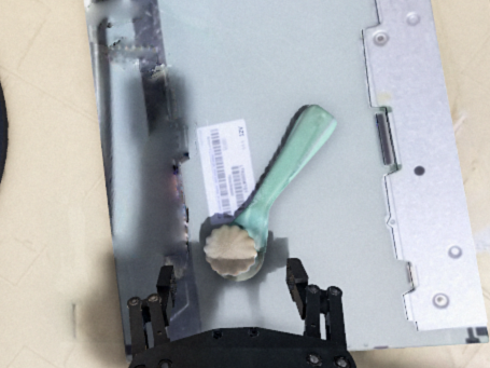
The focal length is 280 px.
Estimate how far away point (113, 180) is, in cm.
23.7
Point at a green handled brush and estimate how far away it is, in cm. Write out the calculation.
Pixel: (241, 250)
Endpoints: (218, 272), (335, 119)
Size in pixels = √((335 − 218)² + (272 − 119)²) = 193 px
Actual size ≈ 13.6 cm
Distance from the camera = focal length × actual size / size in pixels = 280 × 13.6 / 193 = 19.7 cm
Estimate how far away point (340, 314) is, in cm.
13.2
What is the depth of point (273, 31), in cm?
21.8
